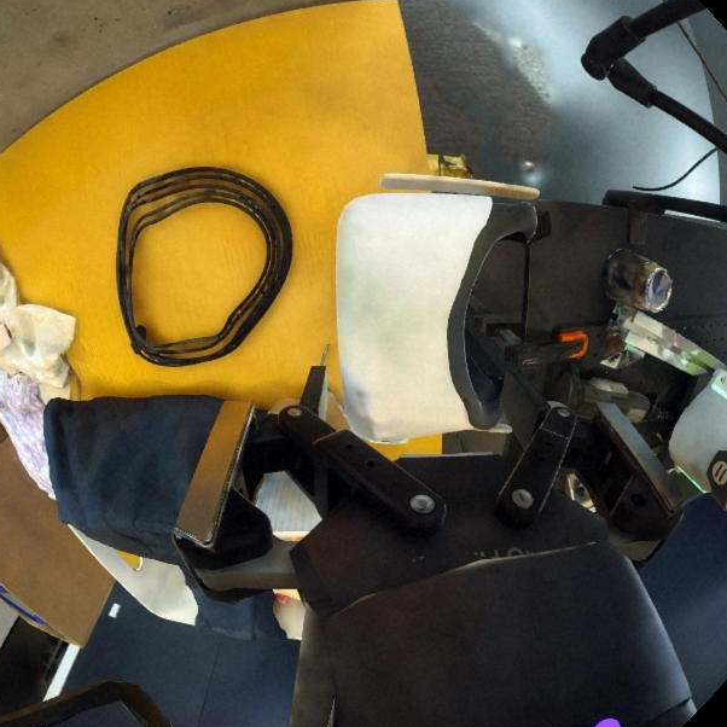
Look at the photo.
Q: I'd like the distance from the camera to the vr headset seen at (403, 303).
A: 19.0cm
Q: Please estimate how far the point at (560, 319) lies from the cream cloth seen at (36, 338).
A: 70.9cm
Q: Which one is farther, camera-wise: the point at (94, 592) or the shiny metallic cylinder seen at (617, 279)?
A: the point at (94, 592)
